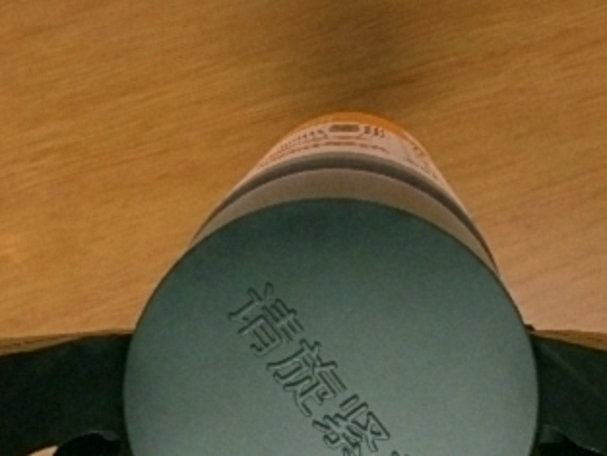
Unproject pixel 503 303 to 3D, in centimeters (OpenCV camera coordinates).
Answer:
(2.4, 0.8, 7.7)

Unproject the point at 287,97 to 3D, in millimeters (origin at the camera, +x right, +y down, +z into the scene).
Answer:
(-5, -48, 231)

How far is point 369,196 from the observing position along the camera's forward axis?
0.253 ft

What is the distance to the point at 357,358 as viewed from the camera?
8.0cm

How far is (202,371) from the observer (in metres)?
0.08

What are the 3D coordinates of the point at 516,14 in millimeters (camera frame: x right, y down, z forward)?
(77, -76, 214)

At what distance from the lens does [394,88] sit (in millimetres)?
226

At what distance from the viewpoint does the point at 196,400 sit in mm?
83

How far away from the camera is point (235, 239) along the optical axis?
77 mm

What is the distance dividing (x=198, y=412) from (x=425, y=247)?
0.111ft

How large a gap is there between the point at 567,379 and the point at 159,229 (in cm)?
19.9

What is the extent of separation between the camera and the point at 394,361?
0.261ft

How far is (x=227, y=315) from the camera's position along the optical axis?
8.0 centimetres

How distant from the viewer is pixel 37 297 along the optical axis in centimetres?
26.3
